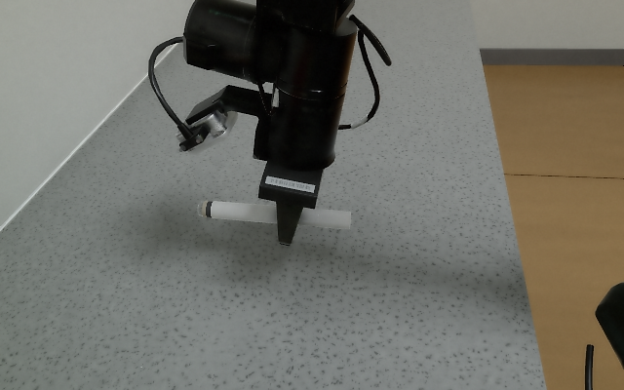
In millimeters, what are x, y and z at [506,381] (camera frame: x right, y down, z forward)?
(149, 143, 425)

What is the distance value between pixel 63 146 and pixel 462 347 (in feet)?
1.82

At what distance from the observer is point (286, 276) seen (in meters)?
0.53

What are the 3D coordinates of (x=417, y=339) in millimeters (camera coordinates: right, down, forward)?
(88, 120, 461)

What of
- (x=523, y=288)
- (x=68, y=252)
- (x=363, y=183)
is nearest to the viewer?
(x=523, y=288)

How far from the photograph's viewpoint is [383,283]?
516 mm

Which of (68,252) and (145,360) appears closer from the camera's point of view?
(145,360)

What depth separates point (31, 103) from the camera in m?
0.66

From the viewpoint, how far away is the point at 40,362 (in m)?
0.47

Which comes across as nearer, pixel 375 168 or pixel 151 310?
pixel 151 310

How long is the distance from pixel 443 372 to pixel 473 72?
0.58 metres

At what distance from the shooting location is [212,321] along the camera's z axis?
0.49 meters

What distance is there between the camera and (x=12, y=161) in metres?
0.63

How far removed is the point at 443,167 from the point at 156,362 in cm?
39.4

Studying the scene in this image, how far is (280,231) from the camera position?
0.50 metres

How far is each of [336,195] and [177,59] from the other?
0.51 m

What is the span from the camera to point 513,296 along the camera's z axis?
494 mm

